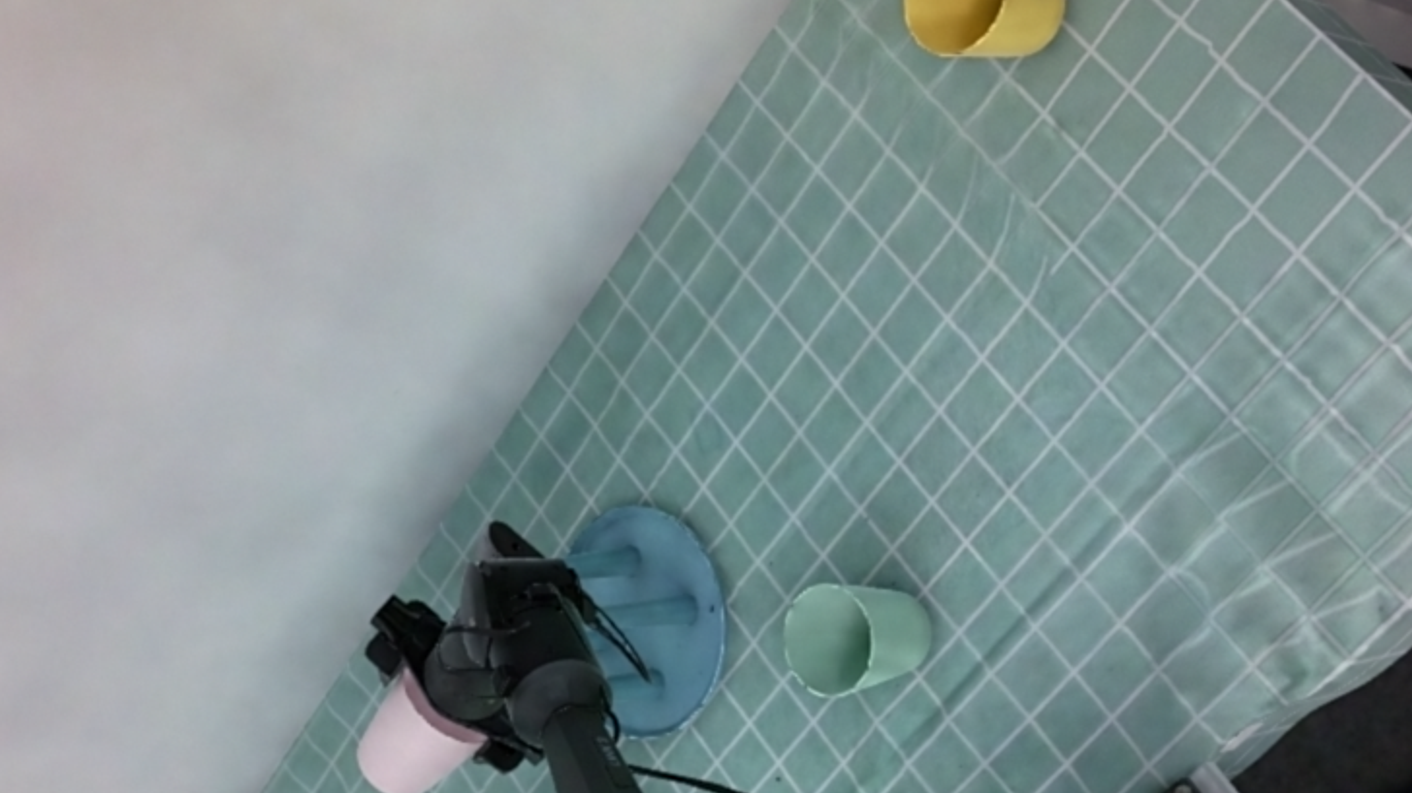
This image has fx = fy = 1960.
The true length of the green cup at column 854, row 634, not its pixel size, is 0.3ft.
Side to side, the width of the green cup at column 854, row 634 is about 0.2ft.
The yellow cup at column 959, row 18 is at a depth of 4.1ft.
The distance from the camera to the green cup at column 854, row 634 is 4.5ft.
